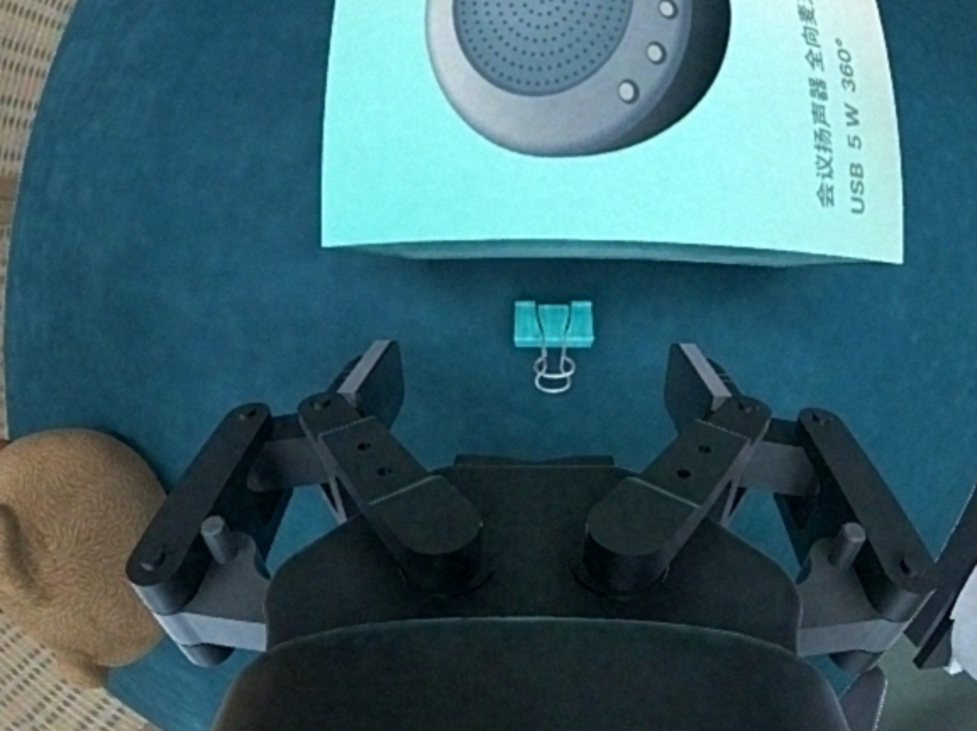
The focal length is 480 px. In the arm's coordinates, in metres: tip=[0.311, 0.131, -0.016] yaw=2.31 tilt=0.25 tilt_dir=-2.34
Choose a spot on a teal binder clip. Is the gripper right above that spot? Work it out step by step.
Teal binder clip: pixel (529, 327)
Spot straight below the gripper: (536, 343)
Offset right in the image ≈ -0.003 m
Offset up in the image ≈ 0.007 m
Image right, in the arm's axes = (cos(yaw), sin(yaw)) = (cos(2.31), sin(2.31)) = (-0.674, 0.739)
Image up, in the arm's axes = (-sin(yaw), cos(yaw)) = (-0.739, -0.674)
Move = offset right * image right + offset up * image up = -0.003 * (-0.674, 0.739) + 0.007 * (-0.739, -0.674) = (-0.003, -0.007) m
Target = tip + move = (0.311, 0.131) + (-0.003, -0.007) = (0.308, 0.124) m
Distance to move = sqrt((-0.003)^2 + (-0.007)^2) = 0.008 m
Lined up (within 0.02 m)? 0.008 < 0.02, so yes
